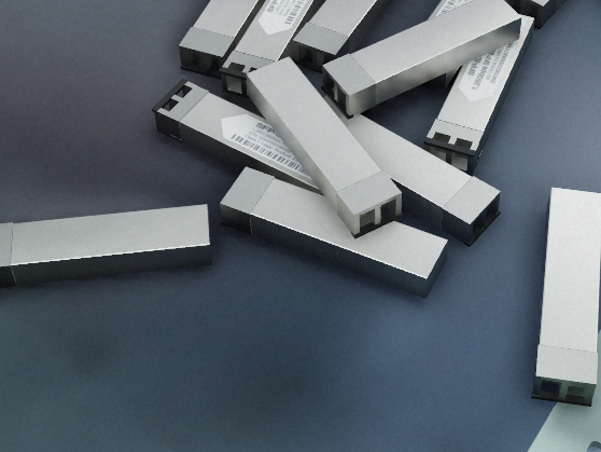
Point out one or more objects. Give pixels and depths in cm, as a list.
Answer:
- transceiver (464, 140): 33.6 cm

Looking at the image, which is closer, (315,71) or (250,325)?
(250,325)

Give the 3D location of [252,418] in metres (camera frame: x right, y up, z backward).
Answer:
(-0.011, -0.044, -0.296)

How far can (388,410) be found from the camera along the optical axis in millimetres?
296

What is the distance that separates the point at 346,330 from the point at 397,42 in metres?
0.085

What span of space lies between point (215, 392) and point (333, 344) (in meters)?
0.030

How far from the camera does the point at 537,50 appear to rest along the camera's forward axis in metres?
0.369

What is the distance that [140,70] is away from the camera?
0.369 m

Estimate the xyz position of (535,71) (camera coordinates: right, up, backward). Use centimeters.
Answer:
(6.7, 4.4, -36.3)

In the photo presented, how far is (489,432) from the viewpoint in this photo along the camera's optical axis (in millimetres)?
291

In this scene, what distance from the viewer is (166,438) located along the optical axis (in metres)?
0.294

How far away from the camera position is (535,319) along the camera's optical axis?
0.309 metres

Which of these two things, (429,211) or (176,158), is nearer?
(429,211)

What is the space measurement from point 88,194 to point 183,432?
77 millimetres

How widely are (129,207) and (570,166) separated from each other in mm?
117

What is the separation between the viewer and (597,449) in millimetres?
291

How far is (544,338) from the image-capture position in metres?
0.295

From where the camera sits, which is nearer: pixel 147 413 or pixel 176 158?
pixel 147 413
